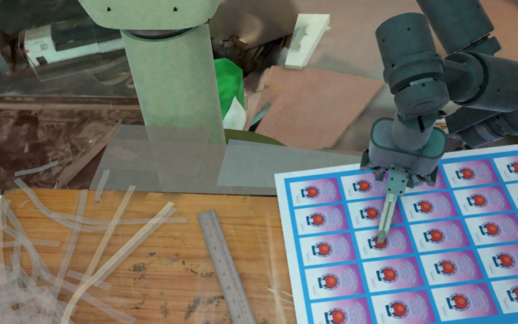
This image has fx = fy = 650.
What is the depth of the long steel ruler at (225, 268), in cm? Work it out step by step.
Real size ≈ 3.1 cm
Edge pixels: (215, 272), (235, 265)
Apparent size = sqrt((235 - 215)^2 + (272 - 265)^2) = 21 px
Distance from the camera = focal length * real size / apparent size = 650 * 3.1 / 21 = 96.0 cm
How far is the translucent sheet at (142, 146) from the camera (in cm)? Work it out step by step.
Real size ≈ 17.5 cm
Edge pixels: (109, 144), (203, 151)
Apparent size = sqrt((203 - 109)^2 + (151 - 144)^2) = 94 px
Distance from the camera = focal length * real size / apparent size = 650 * 17.5 / 94 = 121.0 cm
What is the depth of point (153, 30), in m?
1.070
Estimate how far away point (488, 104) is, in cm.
77.8
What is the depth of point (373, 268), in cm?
94.1
